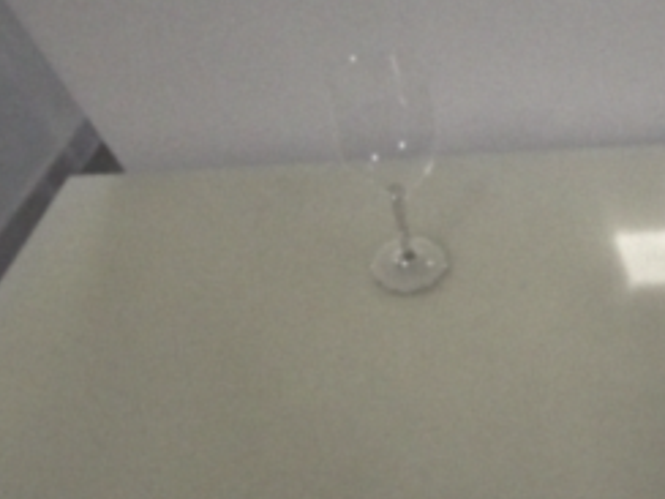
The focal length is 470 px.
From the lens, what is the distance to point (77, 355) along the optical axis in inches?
14.07

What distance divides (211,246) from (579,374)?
29.1 cm

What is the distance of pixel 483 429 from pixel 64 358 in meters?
0.274

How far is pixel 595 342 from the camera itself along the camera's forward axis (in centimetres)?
26.0

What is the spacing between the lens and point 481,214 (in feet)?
1.211

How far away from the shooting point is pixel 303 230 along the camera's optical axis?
15.74 inches

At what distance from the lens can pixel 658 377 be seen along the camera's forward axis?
231mm

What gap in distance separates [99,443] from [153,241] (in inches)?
6.62

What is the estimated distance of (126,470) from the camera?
28.6 centimetres

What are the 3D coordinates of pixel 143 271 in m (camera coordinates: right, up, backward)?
(-0.127, -0.025, -0.404)

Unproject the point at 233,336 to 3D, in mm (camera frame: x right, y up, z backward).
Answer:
(-58, -63, -338)

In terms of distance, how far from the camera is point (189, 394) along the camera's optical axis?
0.313m

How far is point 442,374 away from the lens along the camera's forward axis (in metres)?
0.274

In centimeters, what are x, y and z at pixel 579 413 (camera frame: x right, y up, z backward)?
(14.1, -9.5, -23.1)

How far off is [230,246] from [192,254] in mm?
28

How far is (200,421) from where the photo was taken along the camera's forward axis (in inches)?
11.66

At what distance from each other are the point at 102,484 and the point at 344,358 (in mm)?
143
